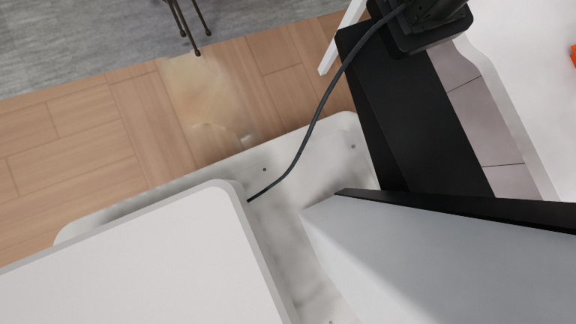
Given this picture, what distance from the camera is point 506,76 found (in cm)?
37.8

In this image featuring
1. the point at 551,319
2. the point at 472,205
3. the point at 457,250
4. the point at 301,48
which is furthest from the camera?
the point at 301,48

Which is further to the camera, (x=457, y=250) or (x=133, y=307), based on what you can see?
(x=133, y=307)

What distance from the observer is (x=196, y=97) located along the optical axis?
1048mm

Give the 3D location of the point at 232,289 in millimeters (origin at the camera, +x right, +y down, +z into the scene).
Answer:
(-80, 183, 308)

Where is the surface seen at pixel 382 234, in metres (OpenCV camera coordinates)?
(0.096, 0.074, 0.218)

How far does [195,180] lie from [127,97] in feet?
2.724

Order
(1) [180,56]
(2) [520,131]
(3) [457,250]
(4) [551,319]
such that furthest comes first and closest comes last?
(1) [180,56], (2) [520,131], (3) [457,250], (4) [551,319]

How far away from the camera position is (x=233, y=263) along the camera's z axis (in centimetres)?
31.1

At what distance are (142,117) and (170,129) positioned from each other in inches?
5.48

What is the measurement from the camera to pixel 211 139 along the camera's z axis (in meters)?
1.037

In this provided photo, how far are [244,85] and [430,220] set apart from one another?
1.047 metres

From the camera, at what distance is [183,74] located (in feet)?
3.449

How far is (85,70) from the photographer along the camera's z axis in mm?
996

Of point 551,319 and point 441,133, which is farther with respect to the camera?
point 441,133

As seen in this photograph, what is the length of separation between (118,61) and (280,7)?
2.803 ft

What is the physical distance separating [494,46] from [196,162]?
1.041 m

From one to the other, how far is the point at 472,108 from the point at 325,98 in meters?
1.061

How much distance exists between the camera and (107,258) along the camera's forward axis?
29.2cm

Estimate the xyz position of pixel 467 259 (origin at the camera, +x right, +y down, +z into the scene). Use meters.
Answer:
(0.114, 0.062, 0.137)

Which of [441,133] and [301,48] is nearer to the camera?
[441,133]

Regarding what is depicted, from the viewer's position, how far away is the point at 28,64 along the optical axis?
0.971 m

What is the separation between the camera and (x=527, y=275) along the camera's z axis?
109 mm
